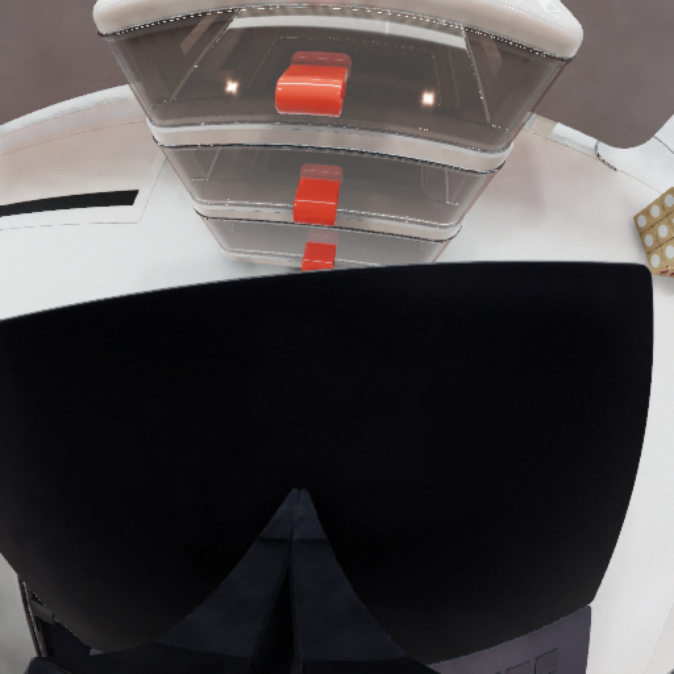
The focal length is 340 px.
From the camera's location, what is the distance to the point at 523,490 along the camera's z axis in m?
0.100

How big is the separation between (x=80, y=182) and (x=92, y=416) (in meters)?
0.244

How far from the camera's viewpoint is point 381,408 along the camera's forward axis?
0.293 ft

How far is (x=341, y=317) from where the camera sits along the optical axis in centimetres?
8.4

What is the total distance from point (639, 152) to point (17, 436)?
1.832ft

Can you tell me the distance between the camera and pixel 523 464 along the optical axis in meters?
0.098

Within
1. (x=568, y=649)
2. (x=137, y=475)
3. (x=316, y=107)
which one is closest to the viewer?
(x=316, y=107)

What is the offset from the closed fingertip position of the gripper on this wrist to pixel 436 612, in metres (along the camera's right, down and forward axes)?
(0.055, 0.073, 0.020)

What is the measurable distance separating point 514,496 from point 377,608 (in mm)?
72

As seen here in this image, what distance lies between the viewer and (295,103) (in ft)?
0.216

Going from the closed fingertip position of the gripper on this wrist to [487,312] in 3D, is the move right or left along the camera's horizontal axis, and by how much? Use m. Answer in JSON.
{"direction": "right", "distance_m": 0.051}

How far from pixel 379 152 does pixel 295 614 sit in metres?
0.122

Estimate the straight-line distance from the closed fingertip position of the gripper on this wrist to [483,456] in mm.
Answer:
58

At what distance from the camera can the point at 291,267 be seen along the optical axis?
0.643ft

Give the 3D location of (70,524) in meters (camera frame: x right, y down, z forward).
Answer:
(-0.107, 0.075, 0.093)

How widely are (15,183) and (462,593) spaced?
0.477m

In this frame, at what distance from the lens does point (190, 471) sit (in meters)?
0.090

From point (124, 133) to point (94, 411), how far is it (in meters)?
0.268

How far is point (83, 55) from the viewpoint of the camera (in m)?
0.169

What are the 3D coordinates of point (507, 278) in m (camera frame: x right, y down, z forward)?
(0.046, -0.016, 0.084)

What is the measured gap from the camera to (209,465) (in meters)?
0.090

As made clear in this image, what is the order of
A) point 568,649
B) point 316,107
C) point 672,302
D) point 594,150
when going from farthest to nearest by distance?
point 594,150 → point 672,302 → point 568,649 → point 316,107

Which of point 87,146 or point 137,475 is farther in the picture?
point 87,146

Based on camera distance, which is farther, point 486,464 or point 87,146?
point 87,146

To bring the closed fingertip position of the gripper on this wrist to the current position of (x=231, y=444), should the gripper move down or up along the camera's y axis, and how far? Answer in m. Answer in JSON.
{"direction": "up", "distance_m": 0.020}

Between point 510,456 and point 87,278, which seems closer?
point 510,456

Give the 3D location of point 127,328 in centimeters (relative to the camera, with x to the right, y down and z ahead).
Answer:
(-5.6, -0.2, 8.0)
